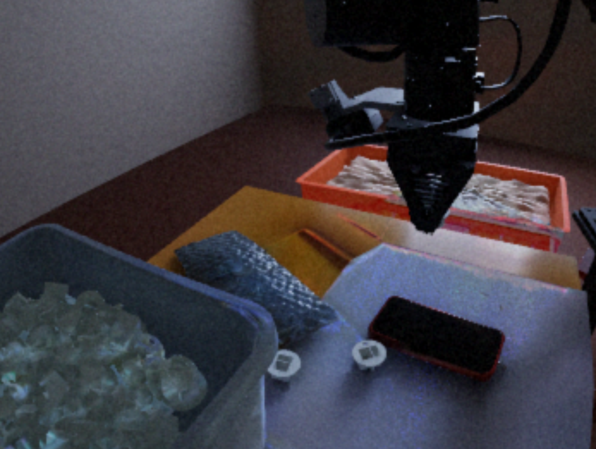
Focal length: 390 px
Ranking the white plastic holder near (371, 348) and the spot at (325, 207) by depth, the farther comes out as the spot at (325, 207).
In this image, the depth of the black red rounded slab near (473, 341) is roughly 0.36 meters.
As for the spot at (426, 434) and the spot at (112, 148), the farther away is the spot at (112, 148).
Of the spot at (330, 190) and the spot at (110, 162), the one in front from the camera's view is the spot at (330, 190).
As the crow flies, the white plastic holder near (371, 348) to the black red rounded slab near (473, 341) is 0.10 meters.
The spot at (392, 372) and the spot at (523, 188) differ in depth, and the closer of them is the spot at (392, 372).
